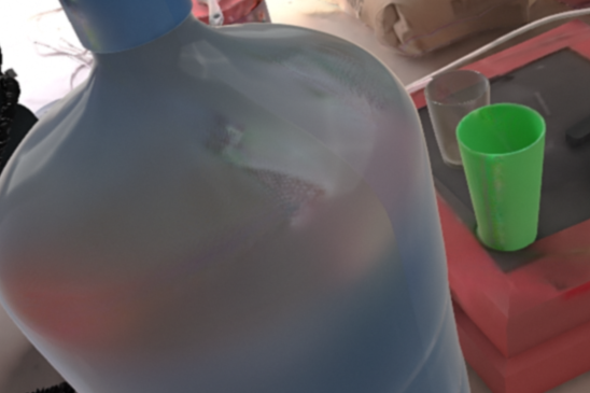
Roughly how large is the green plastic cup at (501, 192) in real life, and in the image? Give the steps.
Physical size ≈ 13.9 cm
Edges: (501, 103), (501, 250)
Apparent size = 250 − 103 = 147 px
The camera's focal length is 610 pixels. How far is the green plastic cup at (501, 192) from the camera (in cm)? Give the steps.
Distance from the camera = focal length × physical size ÷ apparent size = 610 × 13.9 ÷ 147 = 57.7 cm
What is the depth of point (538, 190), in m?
0.55
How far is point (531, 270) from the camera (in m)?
0.56
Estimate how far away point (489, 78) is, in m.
0.82
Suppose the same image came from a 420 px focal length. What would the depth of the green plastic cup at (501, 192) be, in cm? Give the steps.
Distance from the camera = focal length × physical size ÷ apparent size = 420 × 13.9 ÷ 147 = 39.7 cm
